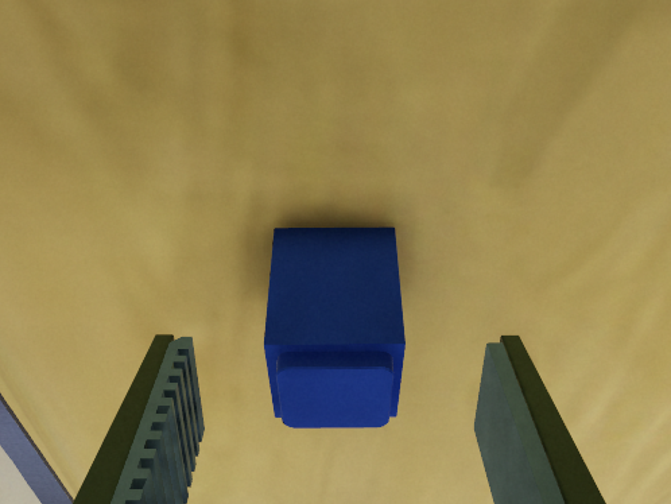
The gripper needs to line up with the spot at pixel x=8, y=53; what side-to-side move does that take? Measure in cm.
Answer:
6.8 cm to the left.
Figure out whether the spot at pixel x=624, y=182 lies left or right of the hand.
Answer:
Right.
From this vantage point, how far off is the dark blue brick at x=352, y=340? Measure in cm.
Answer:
14.6 cm.
